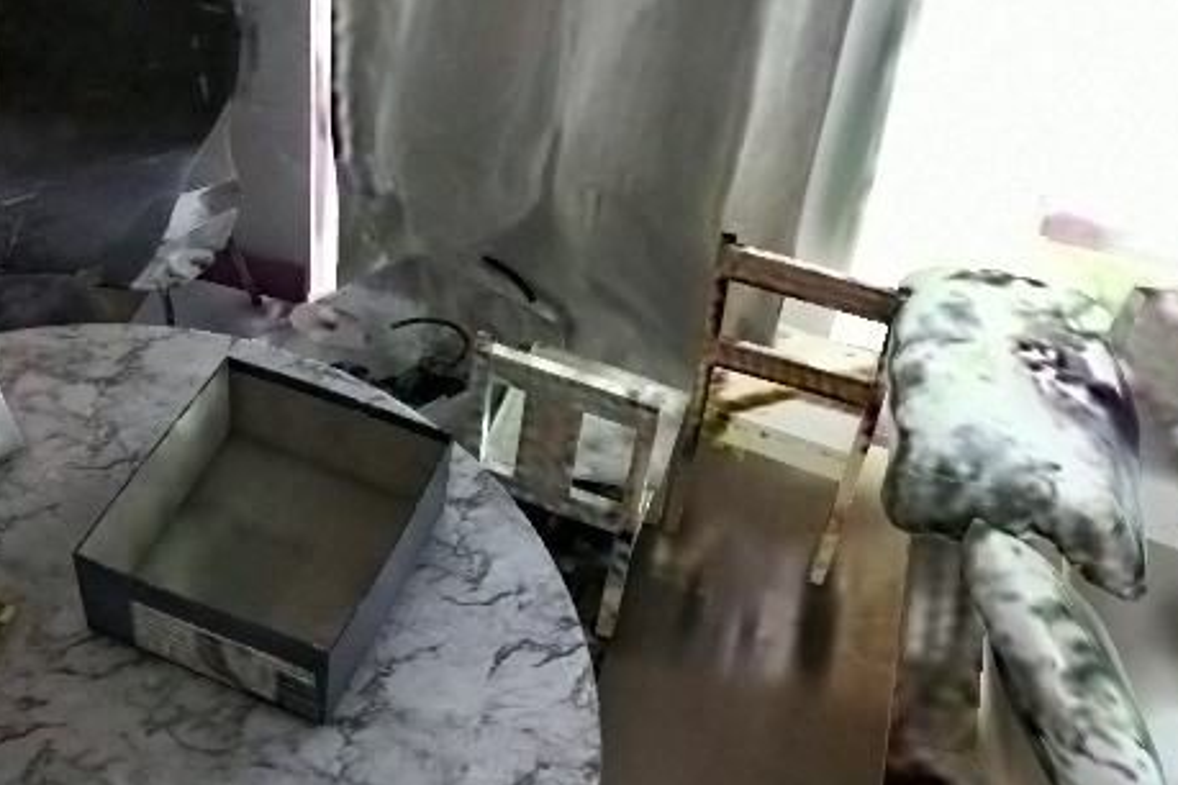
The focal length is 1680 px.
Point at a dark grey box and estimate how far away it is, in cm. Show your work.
Pixel: (283, 545)
Edge pixels: (198, 674), (319, 384)
Size in pixels = sqrt((319 - 198)^2 + (674 - 384)^2) = 314 px
True size: about 33.2 cm
Distance = focal length * true size / size in pixels = 1680 * 33.2 / 314 = 177.6 cm
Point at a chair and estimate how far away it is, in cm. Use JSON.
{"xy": [106, 137], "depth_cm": 276.5}
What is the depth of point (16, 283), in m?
2.48
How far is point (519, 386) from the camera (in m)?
2.32
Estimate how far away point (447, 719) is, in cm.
160.9
